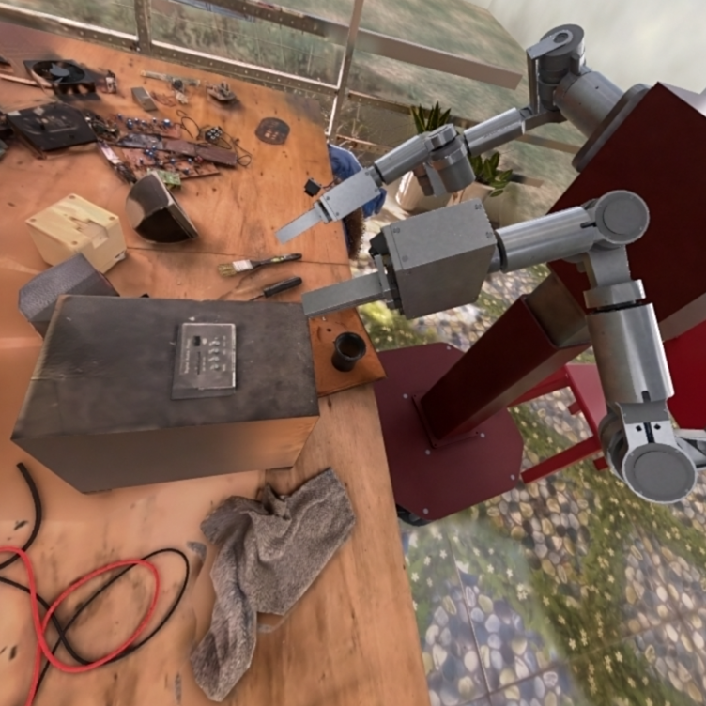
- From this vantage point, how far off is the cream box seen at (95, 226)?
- 63.2 cm.
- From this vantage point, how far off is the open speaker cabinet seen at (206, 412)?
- 38.3 cm.
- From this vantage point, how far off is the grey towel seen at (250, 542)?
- 51.4 cm.
